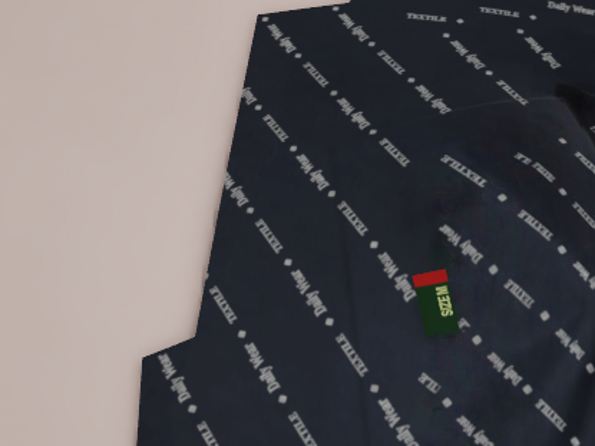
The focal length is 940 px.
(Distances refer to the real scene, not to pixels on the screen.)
direct distance point (287, 373)–point (585, 16): 36.7 centimetres
point (230, 159) depth value: 67.0 centimetres
less depth (point (281, 144) vs point (571, 329)): point (571, 329)
lens-to-point (287, 373) distance: 58.1 centimetres
point (339, 350) z-depth: 58.2 centimetres
